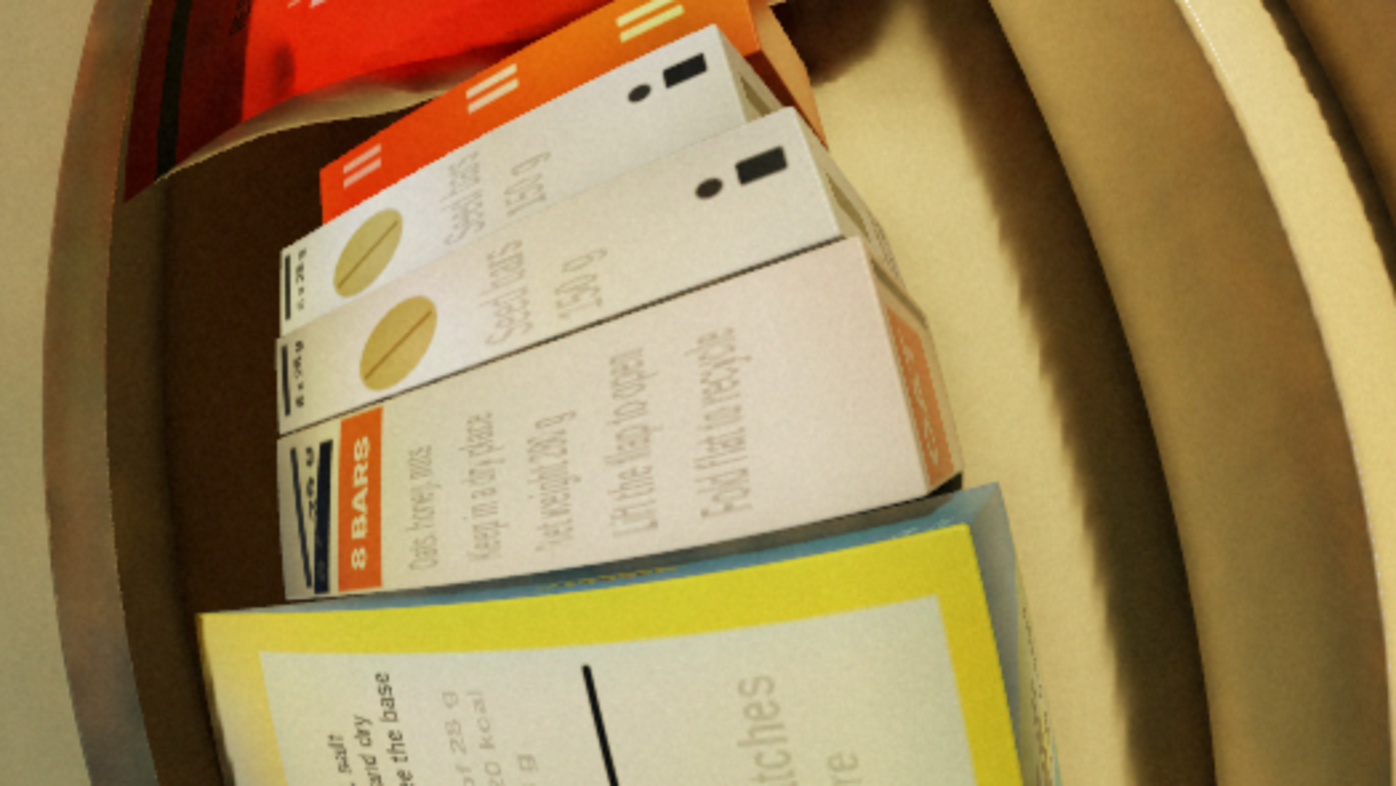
[INFO] object width the wide white carton seen at (741,385): 4.6 centimetres
[INFO] est. distance the wide white carton seen at (741,385) to the slim white carton seen at (707,190): 3.8 centimetres
